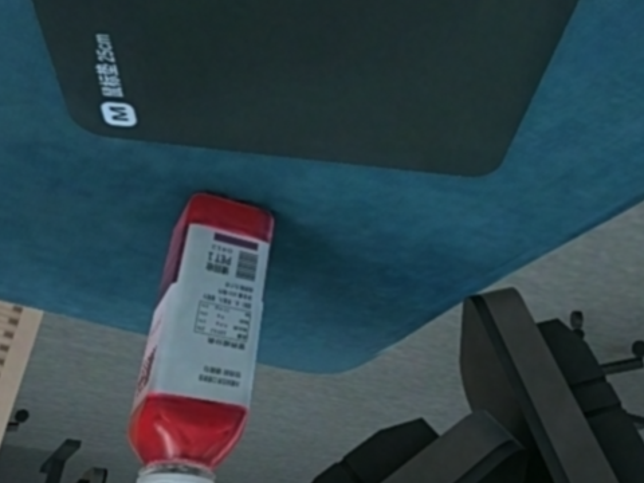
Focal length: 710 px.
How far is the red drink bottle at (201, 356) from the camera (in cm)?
41.6
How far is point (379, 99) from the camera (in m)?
0.380
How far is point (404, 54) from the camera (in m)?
0.352
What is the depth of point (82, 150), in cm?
42.0
